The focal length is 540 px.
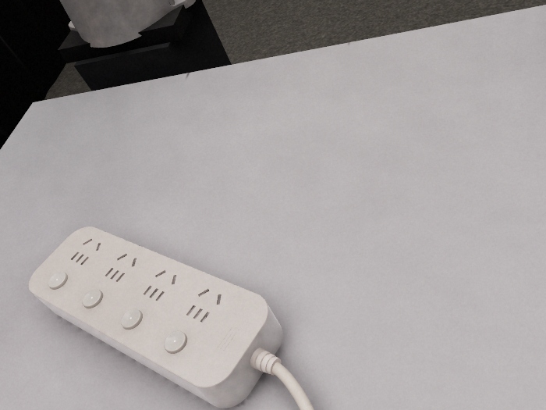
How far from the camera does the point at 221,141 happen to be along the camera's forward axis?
0.519 m

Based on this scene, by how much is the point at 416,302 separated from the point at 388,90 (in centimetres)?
22.1

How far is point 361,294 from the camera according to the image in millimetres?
358

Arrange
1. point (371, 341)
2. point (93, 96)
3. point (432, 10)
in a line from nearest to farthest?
point (371, 341)
point (93, 96)
point (432, 10)

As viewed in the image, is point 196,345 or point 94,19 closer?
point 196,345

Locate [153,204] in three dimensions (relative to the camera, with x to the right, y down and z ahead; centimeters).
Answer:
(-10.6, -0.1, 49.1)

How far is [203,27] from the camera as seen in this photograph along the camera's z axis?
0.784m

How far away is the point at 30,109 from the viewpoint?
2.260 ft

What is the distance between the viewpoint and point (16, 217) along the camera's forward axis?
0.546m

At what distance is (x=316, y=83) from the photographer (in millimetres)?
531

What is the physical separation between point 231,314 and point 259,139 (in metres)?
0.206

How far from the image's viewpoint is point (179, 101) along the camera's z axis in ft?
1.933

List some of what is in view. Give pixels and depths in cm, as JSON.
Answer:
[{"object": "white power strip", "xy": [147, 305], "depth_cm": 37.0}]

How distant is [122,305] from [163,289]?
0.030 metres

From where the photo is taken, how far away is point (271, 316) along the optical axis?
1.112ft

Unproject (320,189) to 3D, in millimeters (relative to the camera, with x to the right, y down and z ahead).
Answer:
(39, -12, 434)

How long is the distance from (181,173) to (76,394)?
208 mm
